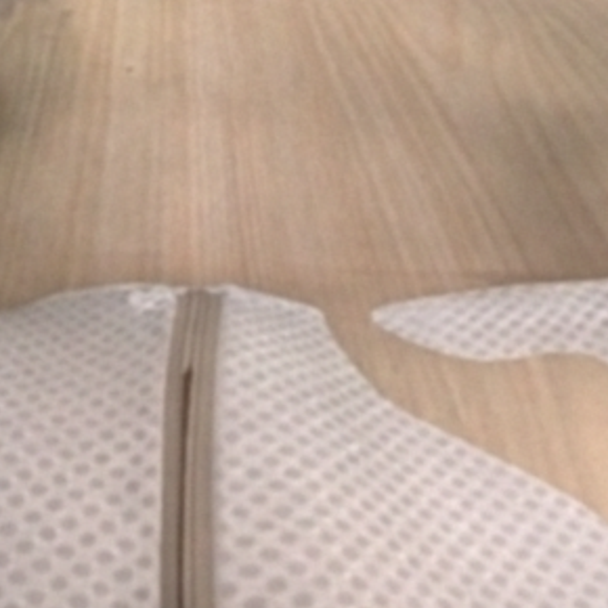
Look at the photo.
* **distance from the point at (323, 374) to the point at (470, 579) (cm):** 4.9
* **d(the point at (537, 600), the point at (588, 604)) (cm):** 0.9
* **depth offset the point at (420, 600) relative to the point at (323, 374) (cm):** -3.4
